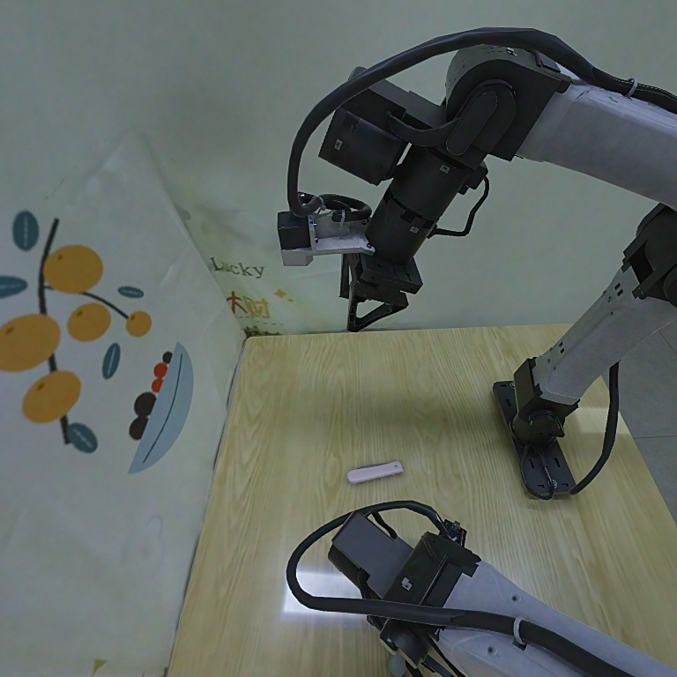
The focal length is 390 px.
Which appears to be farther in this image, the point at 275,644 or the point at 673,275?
the point at 275,644

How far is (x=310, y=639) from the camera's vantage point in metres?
0.500

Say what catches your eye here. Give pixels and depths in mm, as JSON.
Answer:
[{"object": "pink folding knife", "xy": [388, 467], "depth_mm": 629}]

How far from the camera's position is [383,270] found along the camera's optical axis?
0.368m

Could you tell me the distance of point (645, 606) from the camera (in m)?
0.501

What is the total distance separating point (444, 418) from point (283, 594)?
0.374 meters

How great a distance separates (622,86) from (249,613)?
0.681m

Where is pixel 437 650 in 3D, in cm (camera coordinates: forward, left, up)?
(26.2, -6.7, -21.1)

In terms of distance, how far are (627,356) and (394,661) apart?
1673 millimetres

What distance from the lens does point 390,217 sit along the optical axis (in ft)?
1.166

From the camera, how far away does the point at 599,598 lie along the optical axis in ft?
1.670

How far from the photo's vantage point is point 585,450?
639mm

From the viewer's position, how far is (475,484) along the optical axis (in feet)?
2.013

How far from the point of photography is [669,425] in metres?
1.431

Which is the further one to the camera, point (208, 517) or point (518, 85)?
point (208, 517)

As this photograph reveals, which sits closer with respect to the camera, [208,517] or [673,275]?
[673,275]

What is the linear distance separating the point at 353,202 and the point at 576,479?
0.552 metres

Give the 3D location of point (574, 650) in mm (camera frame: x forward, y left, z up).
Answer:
(197, -120, -159)
